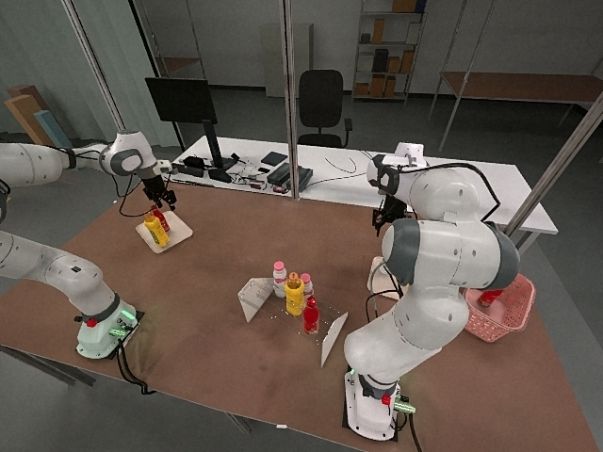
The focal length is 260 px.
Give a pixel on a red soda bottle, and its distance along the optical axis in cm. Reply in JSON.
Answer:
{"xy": [309, 313], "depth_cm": 76.0}

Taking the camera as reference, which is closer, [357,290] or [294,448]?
[357,290]

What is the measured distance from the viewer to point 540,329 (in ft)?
3.423

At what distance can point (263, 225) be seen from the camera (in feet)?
4.993

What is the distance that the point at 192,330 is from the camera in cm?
107.0

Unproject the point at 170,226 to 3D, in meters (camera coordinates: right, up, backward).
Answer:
(-0.772, -0.003, -1.528)

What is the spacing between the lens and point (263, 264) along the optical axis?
1.313 metres

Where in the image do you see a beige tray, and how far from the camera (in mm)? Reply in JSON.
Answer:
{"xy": [181, 234], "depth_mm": 1474}

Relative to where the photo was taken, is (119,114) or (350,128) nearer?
(119,114)

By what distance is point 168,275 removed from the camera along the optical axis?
4.180ft

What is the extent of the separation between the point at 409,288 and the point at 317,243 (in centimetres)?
93.7

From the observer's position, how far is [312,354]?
38.98 inches

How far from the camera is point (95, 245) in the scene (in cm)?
143.3

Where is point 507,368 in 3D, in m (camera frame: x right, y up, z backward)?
(0.744, -0.516, -0.941)

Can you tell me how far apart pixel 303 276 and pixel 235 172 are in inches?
48.38

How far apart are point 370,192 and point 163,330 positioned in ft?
4.569

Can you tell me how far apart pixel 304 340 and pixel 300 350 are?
0.044m

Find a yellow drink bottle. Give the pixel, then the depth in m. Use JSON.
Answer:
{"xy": [292, 287], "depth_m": 0.889}

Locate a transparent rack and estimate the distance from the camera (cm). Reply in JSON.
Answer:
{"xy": [288, 312], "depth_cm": 92.1}

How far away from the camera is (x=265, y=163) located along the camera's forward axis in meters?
2.040

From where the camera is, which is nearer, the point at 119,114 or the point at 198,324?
the point at 198,324
